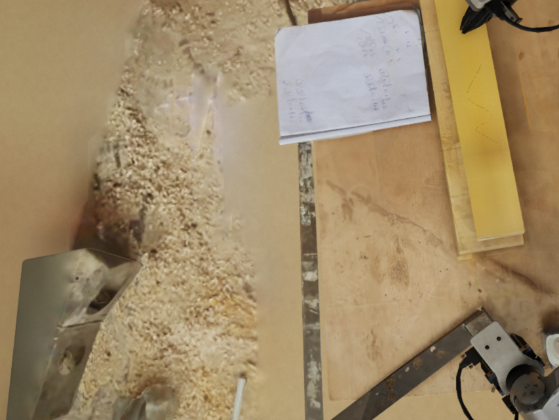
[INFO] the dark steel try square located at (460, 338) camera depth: 5 ft
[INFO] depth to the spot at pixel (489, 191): 5 ft
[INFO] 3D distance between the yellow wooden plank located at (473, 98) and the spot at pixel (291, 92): 1 ft
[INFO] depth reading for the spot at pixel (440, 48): 5 ft
